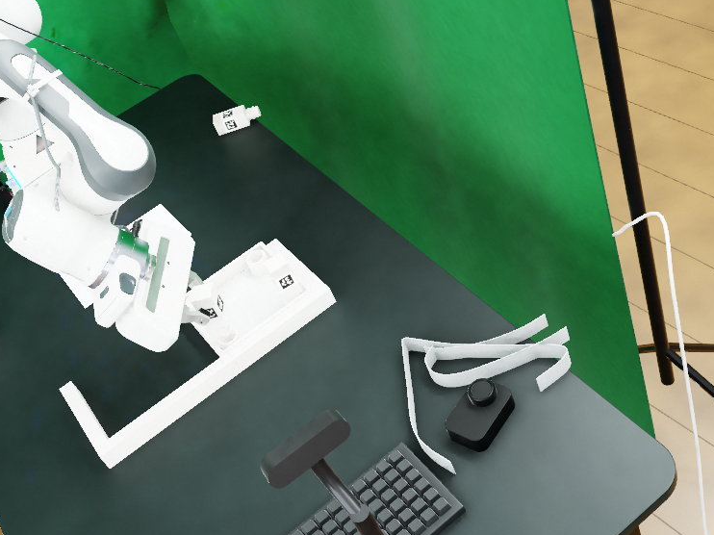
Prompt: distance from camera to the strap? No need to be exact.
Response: It's about 130 centimeters away.

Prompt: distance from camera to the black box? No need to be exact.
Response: It's about 123 centimeters away.

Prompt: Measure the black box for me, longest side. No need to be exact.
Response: around 9 centimeters

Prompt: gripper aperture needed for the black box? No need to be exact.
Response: 6 centimeters or so.

